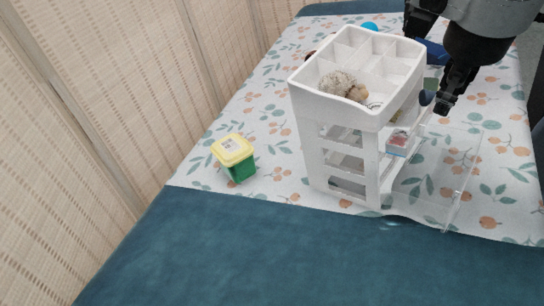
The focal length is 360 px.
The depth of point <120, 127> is 1007 mm.
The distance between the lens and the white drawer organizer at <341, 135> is 601 mm.
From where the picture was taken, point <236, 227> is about 696 mm away.
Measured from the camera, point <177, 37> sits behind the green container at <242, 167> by 373 mm.
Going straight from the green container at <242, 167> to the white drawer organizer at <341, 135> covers 246 mm.
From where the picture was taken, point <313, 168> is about 685 mm away.
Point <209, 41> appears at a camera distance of 1295 mm.
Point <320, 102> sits 559 mm from the camera.
